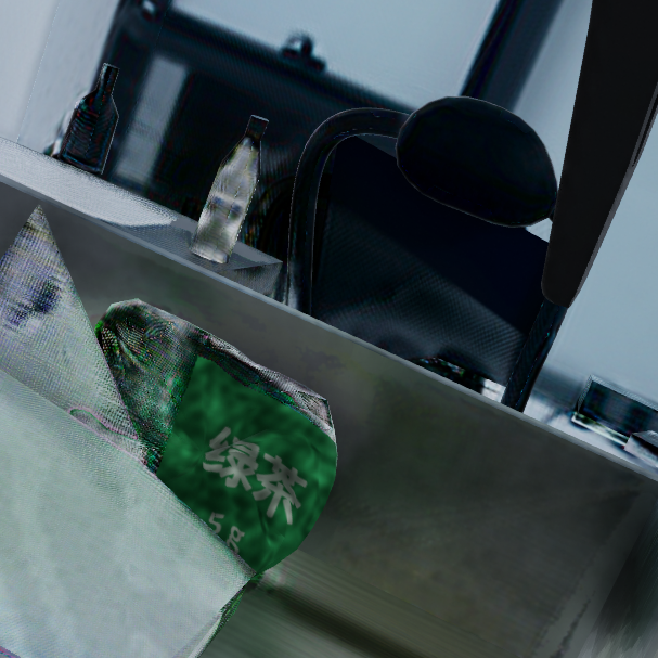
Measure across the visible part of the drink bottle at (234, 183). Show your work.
True size ≈ 21.7 cm
Edges: (207, 258), (260, 117)
Apparent size = √((260 − 207)² + (258 − 117)²) = 151 px
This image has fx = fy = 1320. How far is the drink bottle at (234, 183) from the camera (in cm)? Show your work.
Distance = focal length × true size ÷ apparent size = 1320 × 21.7 ÷ 151 = 189.7 cm
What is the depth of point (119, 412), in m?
0.398
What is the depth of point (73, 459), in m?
0.381
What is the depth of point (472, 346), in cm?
207.8
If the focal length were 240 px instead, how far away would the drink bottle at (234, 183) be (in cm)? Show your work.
Distance = focal length × true size ÷ apparent size = 240 × 21.7 ÷ 151 = 34.5 cm
